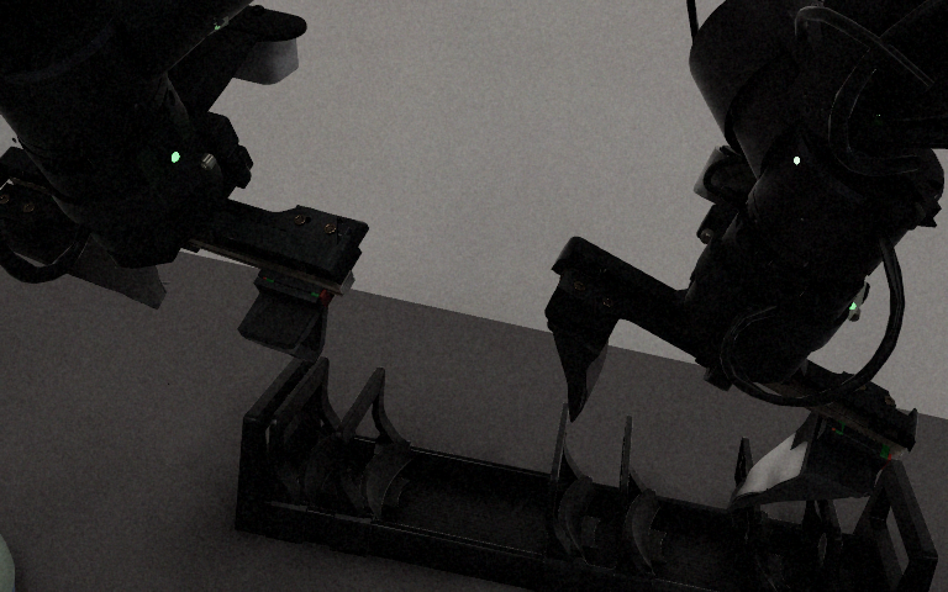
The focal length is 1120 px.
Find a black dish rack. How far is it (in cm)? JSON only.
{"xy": [428, 506], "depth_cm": 72.4}
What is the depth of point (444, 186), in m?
1.032
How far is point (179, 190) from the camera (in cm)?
41.2
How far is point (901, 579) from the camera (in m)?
0.629
